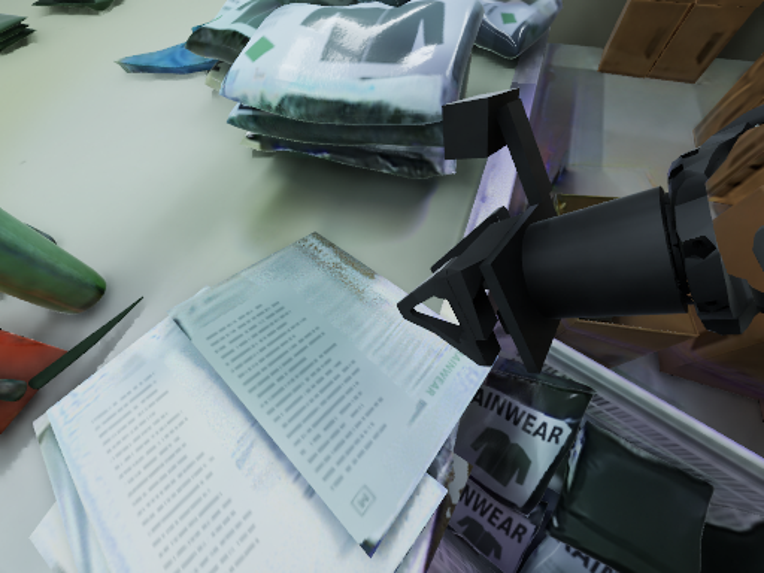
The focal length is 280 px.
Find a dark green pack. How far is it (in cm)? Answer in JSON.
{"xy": [631, 502], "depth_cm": 63.2}
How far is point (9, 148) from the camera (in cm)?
52.9
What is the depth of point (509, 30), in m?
0.544
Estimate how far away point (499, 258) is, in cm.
13.2
